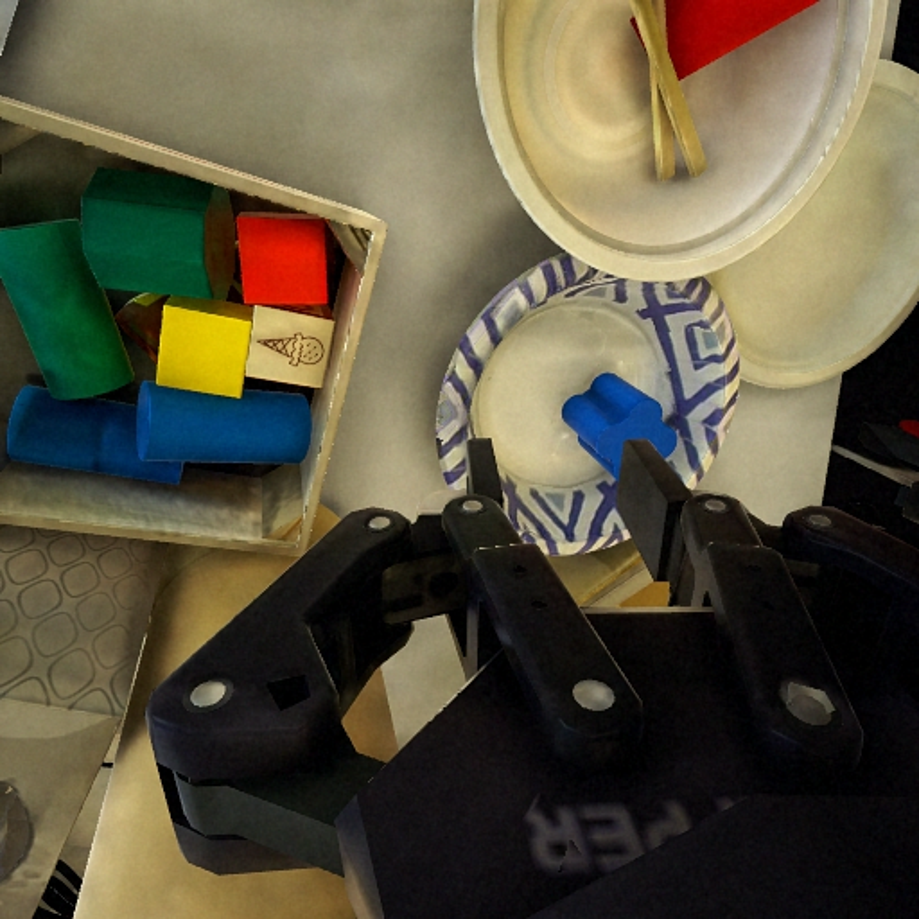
Measure the gap from the fingertips to the eight sided green block at (178, 253).
About 14.0 centimeters
Measure the gap from the fingertips to the blue cylinder at (182, 438).
About 13.6 centimeters
Measure the gap from the fingertips to the blue block at (607, 399).
About 14.1 centimeters
Measure the gap from the fingertips to pixel (318, 487).
About 10.4 centimeters
Measure the gap from the fingertips to the yellow cube at (221, 329).
About 13.1 centimeters
Measure the gap from the fingertips to the chopstick at (697, 158).
About 17.7 centimeters
Am I supposed to move up or down in my camera frame to point at the green cylinder at (63, 347)?
Up
